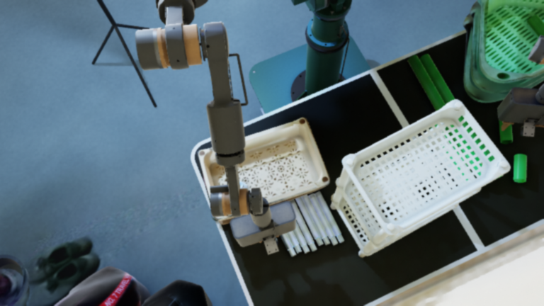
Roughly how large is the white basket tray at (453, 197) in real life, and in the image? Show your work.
True span: about 27.9 cm
Edge pixels: (364, 199), (485, 132)
Apparent span = sqrt((485 - 364)^2 + (199 - 132)^2) = 138 px
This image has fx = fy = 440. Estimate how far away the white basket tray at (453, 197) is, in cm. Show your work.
Depth = focal length * true span / apparent span = 440 * 27.9 / 138 = 89.0 cm
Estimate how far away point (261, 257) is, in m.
1.158
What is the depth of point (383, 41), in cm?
224.2
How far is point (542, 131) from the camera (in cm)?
124.3
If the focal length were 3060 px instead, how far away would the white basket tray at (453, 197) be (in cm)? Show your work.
Depth = focal length * true span / apparent span = 3060 * 27.9 / 138 = 618.7 cm
